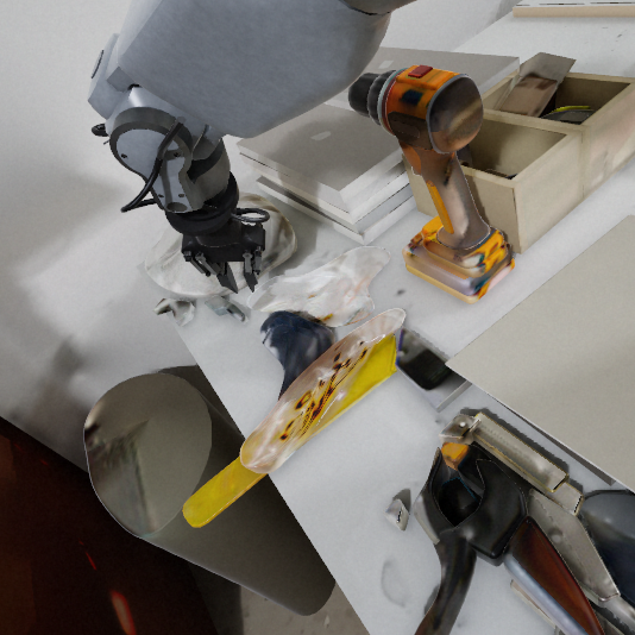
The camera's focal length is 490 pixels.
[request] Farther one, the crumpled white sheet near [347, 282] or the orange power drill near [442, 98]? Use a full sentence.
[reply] In this photo, of the crumpled white sheet near [347, 282] and the orange power drill near [442, 98], the more distant one is the crumpled white sheet.
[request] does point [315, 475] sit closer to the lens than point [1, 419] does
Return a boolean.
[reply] True
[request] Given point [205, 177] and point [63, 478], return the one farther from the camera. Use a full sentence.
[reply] Comparing how far point [205, 177] and point [63, 478] are from the camera, the farther is point [63, 478].
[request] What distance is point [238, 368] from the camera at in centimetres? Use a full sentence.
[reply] Point [238, 368] lies at roughly 59.9 cm from the camera.
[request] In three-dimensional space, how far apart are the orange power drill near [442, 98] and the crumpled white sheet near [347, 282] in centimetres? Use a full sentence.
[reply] The straight-line distance between the orange power drill near [442, 98] and the crumpled white sheet near [347, 282] is 27.5 cm.
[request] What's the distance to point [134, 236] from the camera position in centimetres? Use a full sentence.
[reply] Point [134, 236] is at a depth of 100.0 cm.
